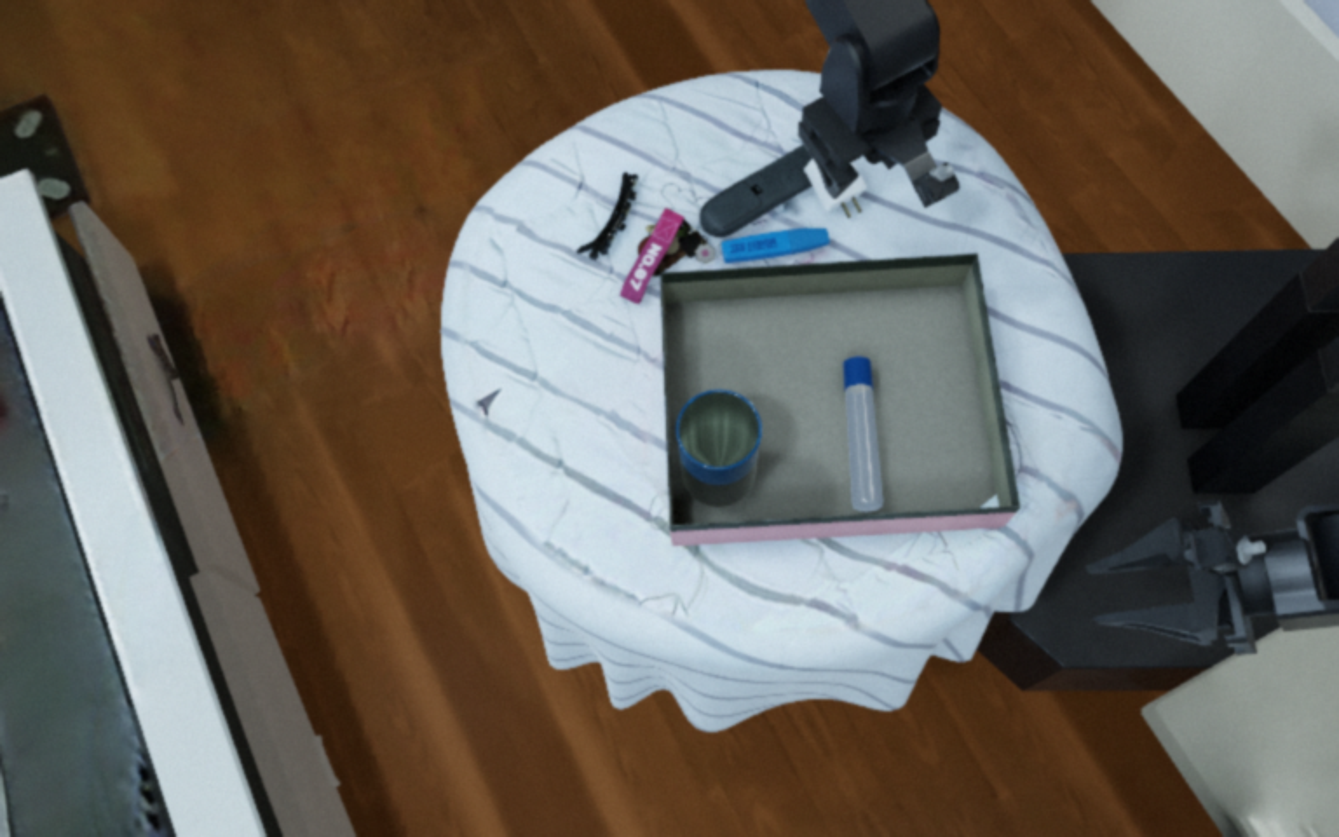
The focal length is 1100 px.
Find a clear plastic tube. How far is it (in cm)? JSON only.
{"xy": [855, 401], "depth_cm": 97.0}
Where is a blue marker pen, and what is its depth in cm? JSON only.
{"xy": [781, 248], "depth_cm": 104.4}
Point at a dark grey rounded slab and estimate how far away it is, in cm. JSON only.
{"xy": [736, 217], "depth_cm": 105.1}
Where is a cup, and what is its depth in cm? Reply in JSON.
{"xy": [713, 433], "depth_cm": 96.4}
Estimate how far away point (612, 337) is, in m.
1.031
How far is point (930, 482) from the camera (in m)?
0.965
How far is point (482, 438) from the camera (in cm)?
100.3
